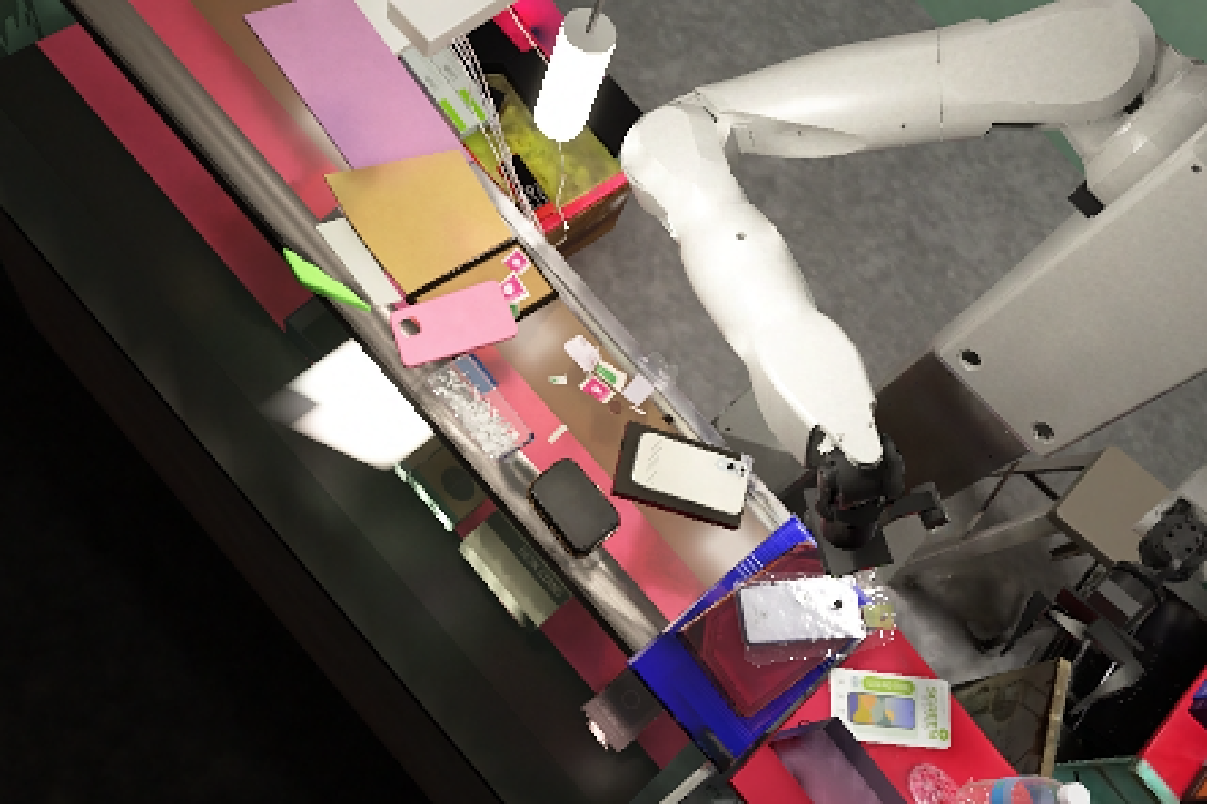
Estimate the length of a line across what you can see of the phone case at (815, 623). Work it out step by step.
Actual size ≈ 10.2 cm
Opposite edges: (811, 572), (819, 656)
Apparent size = sqrt((819 - 811)^2 + (656 - 572)^2) = 84 px
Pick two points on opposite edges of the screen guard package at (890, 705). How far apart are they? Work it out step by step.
Actual size ≈ 8.4 cm
Opposite edges: (887, 743), (894, 676)
Apparent size = sqrt((894 - 887)^2 + (743 - 676)^2) = 67 px
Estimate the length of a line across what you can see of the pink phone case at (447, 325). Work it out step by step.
Actual size ≈ 15.4 cm
Opposite edges: (395, 341), (509, 307)
Apparent size = sqrt((509 - 395)^2 + (341 - 307)^2) = 119 px
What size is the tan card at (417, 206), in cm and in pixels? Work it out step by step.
Actual size ≈ 16.8 cm
Opposite edges: (392, 160), (453, 269)
Apparent size = sqrt((453 - 392)^2 + (269 - 160)^2) = 125 px
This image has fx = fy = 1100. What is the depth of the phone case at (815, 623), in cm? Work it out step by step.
Depth = focal length * actual size / apparent size = 1100 * 10.2 / 84 = 133.6 cm
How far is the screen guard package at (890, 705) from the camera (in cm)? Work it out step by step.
Depth = focal length * actual size / apparent size = 1100 * 8.4 / 67 = 137.9 cm
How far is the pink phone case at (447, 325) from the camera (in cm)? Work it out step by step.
Depth = focal length * actual size / apparent size = 1100 * 15.4 / 119 = 142.4 cm
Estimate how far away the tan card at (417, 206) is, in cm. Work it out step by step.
Depth = focal length * actual size / apparent size = 1100 * 16.8 / 125 = 147.8 cm
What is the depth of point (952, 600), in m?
2.68
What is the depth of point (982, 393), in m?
1.32
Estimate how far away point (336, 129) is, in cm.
144.1
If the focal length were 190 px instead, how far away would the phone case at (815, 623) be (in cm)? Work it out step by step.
Depth = focal length * actual size / apparent size = 190 * 10.2 / 84 = 23.1 cm
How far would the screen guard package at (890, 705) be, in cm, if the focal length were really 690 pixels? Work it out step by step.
Depth = focal length * actual size / apparent size = 690 * 8.4 / 67 = 86.5 cm
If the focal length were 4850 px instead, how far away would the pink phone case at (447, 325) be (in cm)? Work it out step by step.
Depth = focal length * actual size / apparent size = 4850 * 15.4 / 119 = 627.6 cm
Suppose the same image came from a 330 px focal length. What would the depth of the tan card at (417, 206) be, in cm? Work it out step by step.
Depth = focal length * actual size / apparent size = 330 * 16.8 / 125 = 44.4 cm
